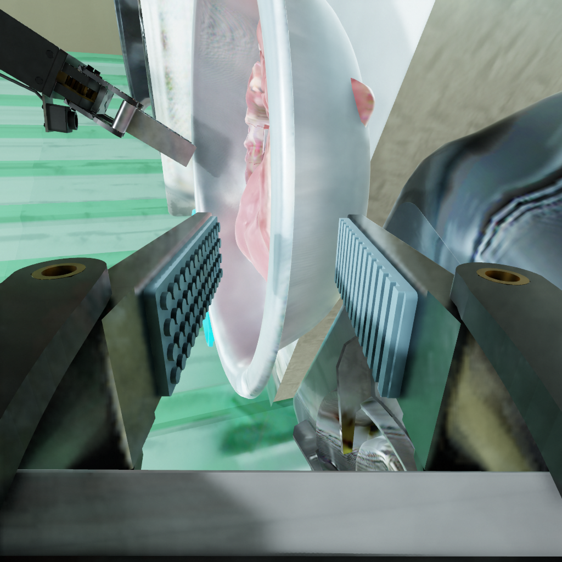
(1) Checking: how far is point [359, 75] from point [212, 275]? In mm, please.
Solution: Roughly 136 mm
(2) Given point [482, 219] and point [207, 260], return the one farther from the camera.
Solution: Point [482, 219]
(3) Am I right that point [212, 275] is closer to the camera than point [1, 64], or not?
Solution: Yes
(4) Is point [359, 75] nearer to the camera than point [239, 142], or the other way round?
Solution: Point [359, 75]
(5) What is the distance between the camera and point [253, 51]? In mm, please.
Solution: Roughly 292 mm
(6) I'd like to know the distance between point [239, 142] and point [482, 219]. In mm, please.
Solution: Roughly 298 mm
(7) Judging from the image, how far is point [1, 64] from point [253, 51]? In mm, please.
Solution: Roughly 203 mm
